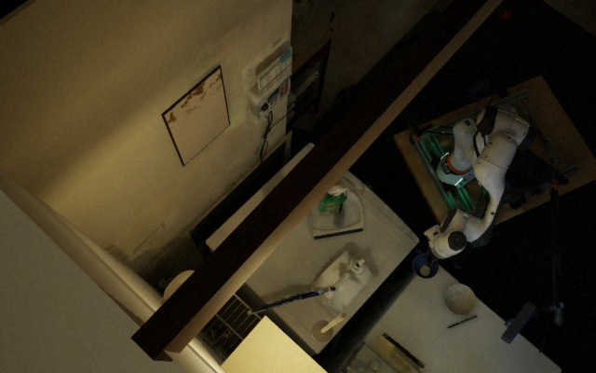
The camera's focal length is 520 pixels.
The straight-line distance between pixel [426, 191] and the blue cup at [417, 263] is 0.5 m.
The straight-line distance between pixel [114, 199] and the large white detergent jug at [354, 274] is 1.0 m.
The straight-line distance between pixel [424, 237] and pixel [239, 9] is 2.4 m.
